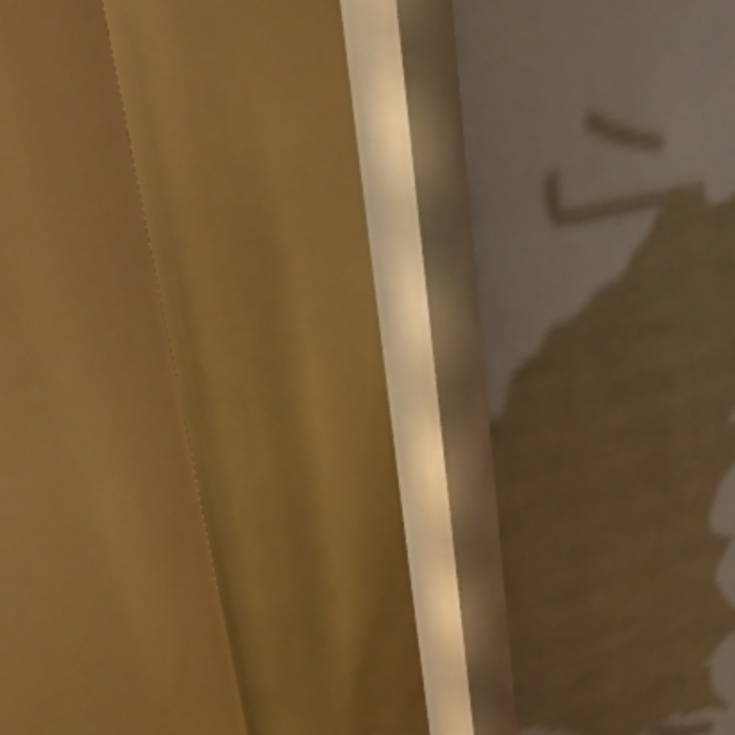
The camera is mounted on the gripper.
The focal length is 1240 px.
Figure out whether the surface at <208, 72> or the surface at <288, 612> is nearer the camera. the surface at <208, 72>
Let me know how far beyond the surface at <619, 700> the surface at <263, 97> sits along the viewing direction. [centimeters] Round it. 17 cm
Which object lies further away from the lens, the surface at <526, 20> or the surface at <546, 680>? the surface at <546, 680>
Give me the range from the camera to the surface at <542, 228>. [centimeters] Round it. 15 cm
How far apart are the surface at <288, 612> and the surface at <208, 72> in real space, point to point in centimeters? Round it. 16 cm
